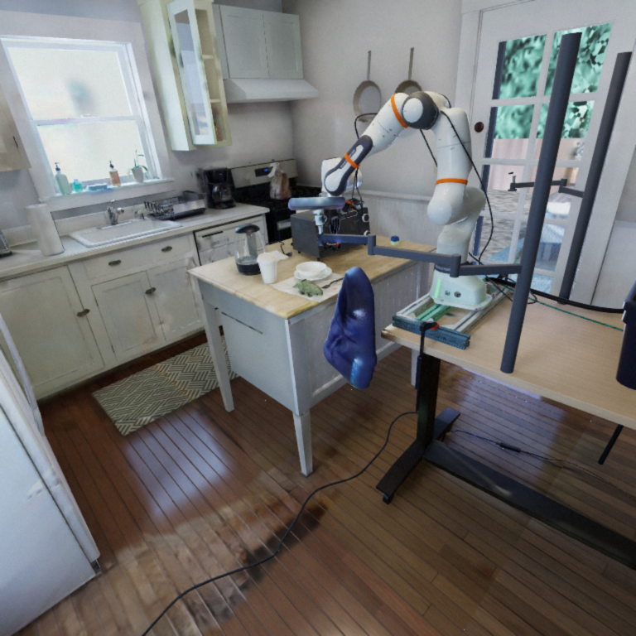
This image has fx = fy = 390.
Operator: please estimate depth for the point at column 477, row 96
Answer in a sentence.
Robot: The camera depth at the point at column 477, row 96 is 256 centimeters.
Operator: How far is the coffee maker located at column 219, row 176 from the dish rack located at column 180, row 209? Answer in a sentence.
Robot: The vector from the coffee maker located at column 219, row 176 to the dish rack located at column 180, row 209 has a length of 47 centimeters.
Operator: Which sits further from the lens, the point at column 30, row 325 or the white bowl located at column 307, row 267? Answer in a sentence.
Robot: Of the white bowl located at column 307, row 267 and the point at column 30, row 325, the camera is farther from the point at column 30, row 325.
